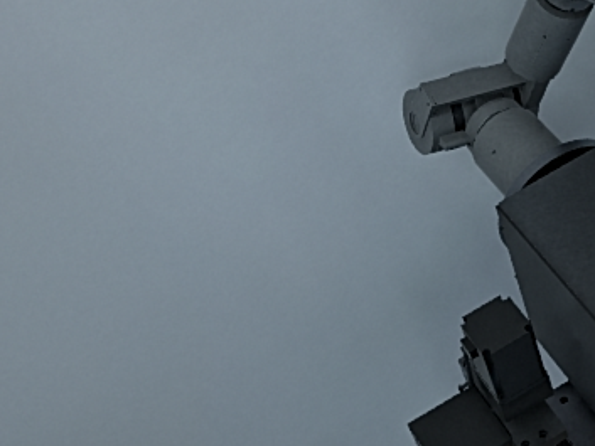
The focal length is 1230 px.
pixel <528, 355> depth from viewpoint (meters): 1.16
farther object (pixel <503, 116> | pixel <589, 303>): pixel <503, 116>
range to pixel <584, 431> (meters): 1.36
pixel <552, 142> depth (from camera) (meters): 1.41
